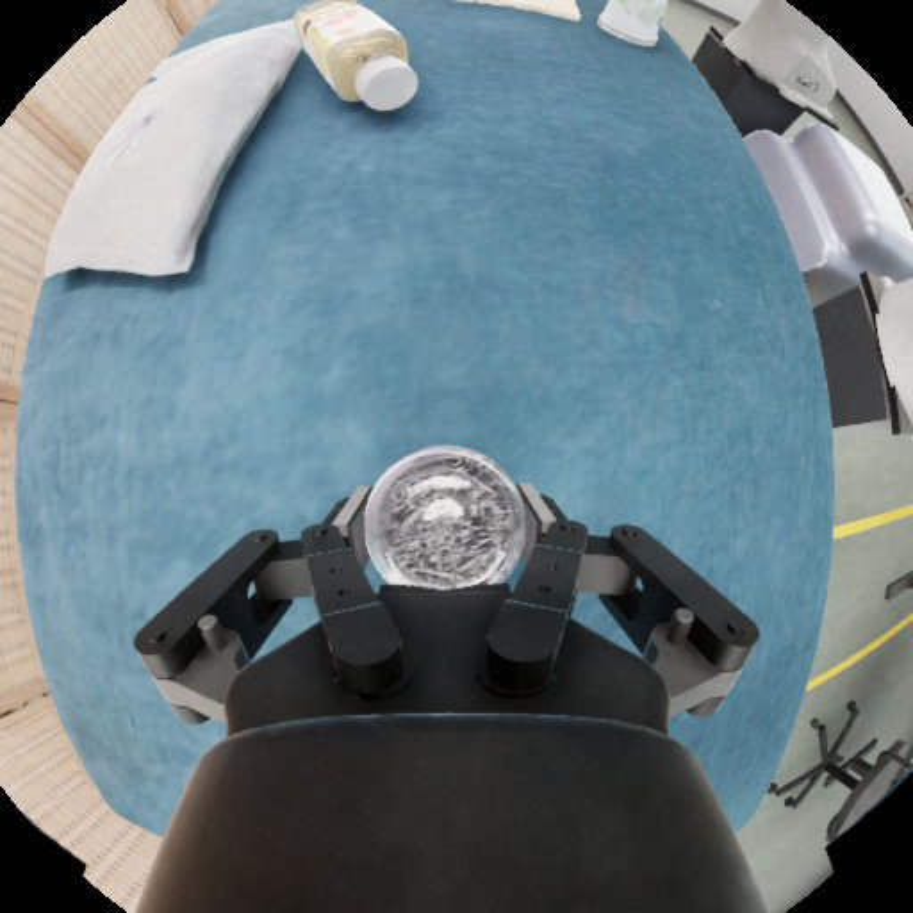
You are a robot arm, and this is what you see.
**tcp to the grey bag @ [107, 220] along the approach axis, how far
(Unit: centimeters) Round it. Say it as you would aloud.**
Seven centimetres.

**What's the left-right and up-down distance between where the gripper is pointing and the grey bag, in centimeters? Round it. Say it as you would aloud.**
Twenty-five centimetres left / eighteen centimetres up.

